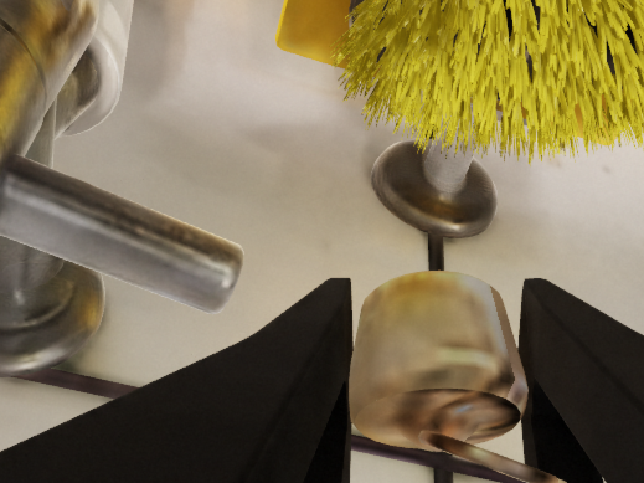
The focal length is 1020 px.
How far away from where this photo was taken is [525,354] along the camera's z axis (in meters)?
0.124

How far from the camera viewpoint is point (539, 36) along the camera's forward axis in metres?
0.249

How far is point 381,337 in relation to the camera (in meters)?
0.122

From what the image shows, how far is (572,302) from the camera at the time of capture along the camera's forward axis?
11.0 cm

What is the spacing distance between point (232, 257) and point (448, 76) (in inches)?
4.77

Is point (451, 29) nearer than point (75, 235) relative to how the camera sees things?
No

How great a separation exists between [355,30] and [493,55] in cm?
3.5

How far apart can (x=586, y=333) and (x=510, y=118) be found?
0.191 meters

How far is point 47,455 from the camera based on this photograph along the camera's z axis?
2.57 inches

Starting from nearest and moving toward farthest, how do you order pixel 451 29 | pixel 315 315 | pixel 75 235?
pixel 315 315 < pixel 75 235 < pixel 451 29

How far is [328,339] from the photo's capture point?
99 millimetres

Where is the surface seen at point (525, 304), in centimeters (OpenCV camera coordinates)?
(2.5, 0.8, 12.5)

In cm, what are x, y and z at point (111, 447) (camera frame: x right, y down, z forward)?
(-1.3, 1.3, 6.6)

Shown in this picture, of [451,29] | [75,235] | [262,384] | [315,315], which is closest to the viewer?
[262,384]

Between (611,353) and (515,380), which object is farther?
(515,380)

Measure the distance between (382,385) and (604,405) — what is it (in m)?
0.039

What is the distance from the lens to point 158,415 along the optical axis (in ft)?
0.239

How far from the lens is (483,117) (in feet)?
0.881

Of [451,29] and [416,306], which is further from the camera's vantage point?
[451,29]

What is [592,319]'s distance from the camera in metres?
0.101

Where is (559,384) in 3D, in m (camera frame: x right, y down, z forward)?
(0.024, 0.014, 0.101)
